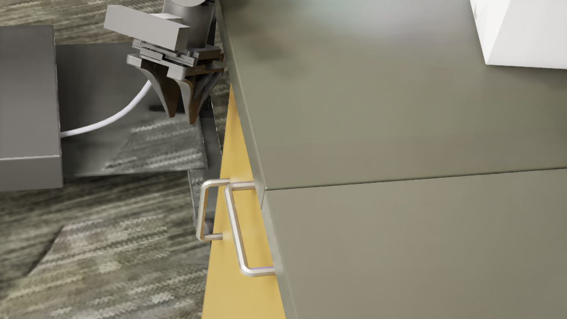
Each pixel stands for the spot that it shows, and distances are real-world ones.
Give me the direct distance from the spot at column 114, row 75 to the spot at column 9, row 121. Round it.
1 ft

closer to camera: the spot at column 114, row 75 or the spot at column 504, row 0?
the spot at column 504, row 0

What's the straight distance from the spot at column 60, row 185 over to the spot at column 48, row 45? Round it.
1 ft

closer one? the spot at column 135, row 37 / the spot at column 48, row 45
the spot at column 135, row 37

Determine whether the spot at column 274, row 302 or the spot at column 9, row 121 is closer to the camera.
the spot at column 274, row 302

